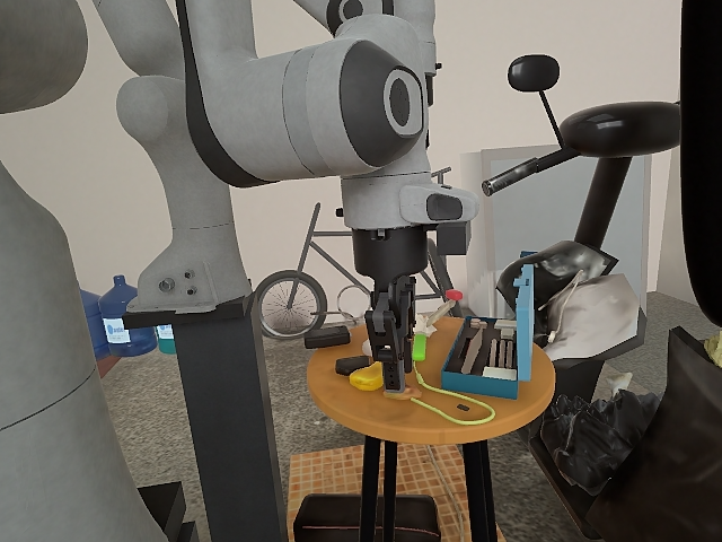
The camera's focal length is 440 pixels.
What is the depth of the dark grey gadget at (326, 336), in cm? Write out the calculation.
Real size ≈ 6.7 cm
Endpoints: (303, 340), (350, 334)
Apparent size = √((350 − 303)² + (340 − 334)²) = 47 px
Depth = focal length × real size / apparent size = 440 × 6.7 / 47 = 62.7 cm
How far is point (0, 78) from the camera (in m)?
0.211
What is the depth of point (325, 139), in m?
0.298
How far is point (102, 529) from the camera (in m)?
0.224
